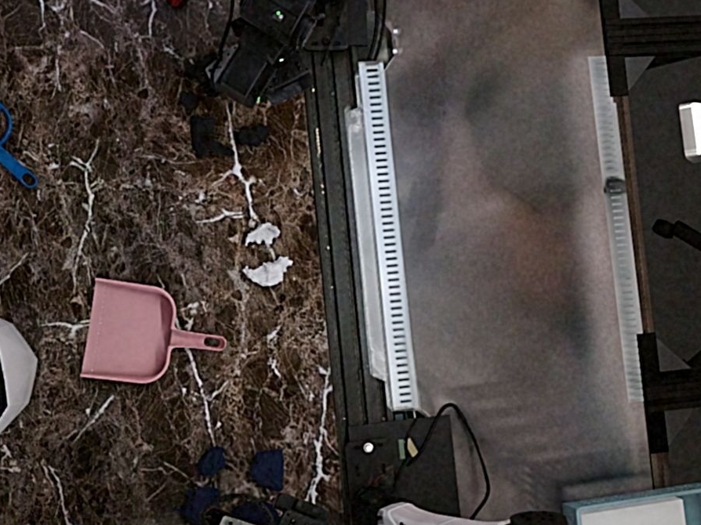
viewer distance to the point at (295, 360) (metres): 1.23
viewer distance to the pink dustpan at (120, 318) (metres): 1.20
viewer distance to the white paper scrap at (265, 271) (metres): 1.22
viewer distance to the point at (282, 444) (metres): 1.22
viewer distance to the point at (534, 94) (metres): 1.32
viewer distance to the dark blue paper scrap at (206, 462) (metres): 1.18
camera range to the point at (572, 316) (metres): 1.30
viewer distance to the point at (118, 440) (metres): 1.18
